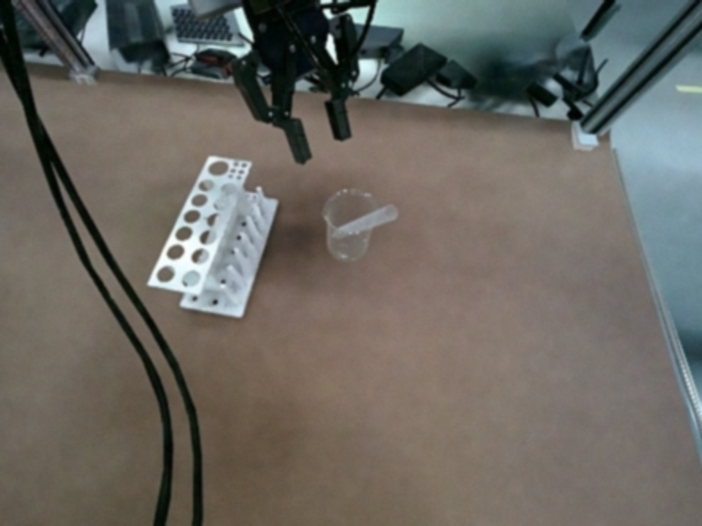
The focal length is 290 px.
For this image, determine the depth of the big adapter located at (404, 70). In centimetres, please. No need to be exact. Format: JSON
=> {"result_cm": 68}
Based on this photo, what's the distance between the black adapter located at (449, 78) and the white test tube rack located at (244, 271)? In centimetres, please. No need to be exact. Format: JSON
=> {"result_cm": 62}
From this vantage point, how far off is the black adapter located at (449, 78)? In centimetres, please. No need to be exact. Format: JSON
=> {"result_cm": 68}
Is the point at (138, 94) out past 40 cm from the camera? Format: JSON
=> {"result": true}
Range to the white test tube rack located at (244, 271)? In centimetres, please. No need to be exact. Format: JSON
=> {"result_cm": 45}
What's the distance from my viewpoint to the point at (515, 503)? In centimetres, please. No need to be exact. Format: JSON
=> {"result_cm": 37}
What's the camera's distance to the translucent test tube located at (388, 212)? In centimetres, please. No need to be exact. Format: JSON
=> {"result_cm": 36}
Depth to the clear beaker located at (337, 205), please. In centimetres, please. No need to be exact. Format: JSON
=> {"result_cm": 44}
